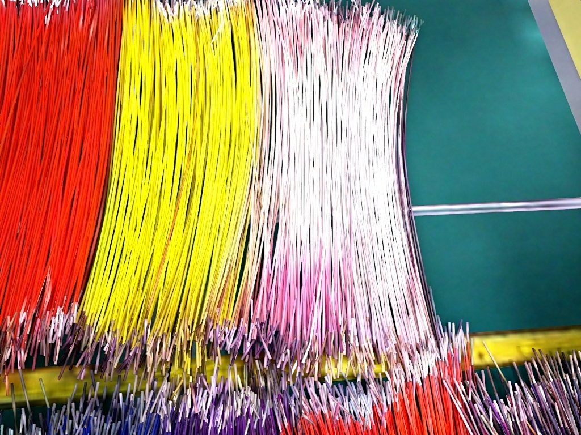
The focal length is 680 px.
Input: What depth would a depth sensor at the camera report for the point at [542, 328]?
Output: Around 14.7 in
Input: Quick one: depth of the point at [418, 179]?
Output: Around 16.1 in
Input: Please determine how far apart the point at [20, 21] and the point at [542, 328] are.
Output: Around 14.0 in
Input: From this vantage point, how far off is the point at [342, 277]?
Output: Around 14.5 in
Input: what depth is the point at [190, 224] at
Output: Around 14.5 in
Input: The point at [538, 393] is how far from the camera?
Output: Around 13.6 in
